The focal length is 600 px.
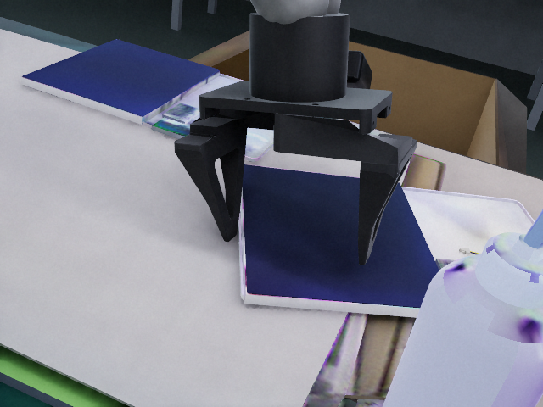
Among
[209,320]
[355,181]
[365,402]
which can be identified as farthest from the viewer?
[355,181]

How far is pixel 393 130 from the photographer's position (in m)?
1.200

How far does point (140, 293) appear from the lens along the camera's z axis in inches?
13.70

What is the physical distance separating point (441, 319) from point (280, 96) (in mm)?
151

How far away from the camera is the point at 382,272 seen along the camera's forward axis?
15.13 inches

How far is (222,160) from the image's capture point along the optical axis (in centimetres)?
40.5

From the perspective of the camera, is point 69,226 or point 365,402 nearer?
point 365,402

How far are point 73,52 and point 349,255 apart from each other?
0.415 meters

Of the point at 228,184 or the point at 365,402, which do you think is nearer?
the point at 365,402

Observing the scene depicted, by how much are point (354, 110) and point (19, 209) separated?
0.771 ft

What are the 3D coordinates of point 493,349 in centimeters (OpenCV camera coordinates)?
(8.4, 5.6, 22.6)

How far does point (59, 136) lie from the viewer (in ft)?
1.602

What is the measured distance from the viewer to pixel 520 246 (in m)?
0.229

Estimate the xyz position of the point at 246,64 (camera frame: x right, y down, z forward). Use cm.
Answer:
(-4.4, -24.4, 104.7)

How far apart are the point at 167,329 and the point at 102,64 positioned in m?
0.365

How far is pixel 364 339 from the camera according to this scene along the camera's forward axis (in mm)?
352

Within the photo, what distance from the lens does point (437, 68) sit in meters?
1.111
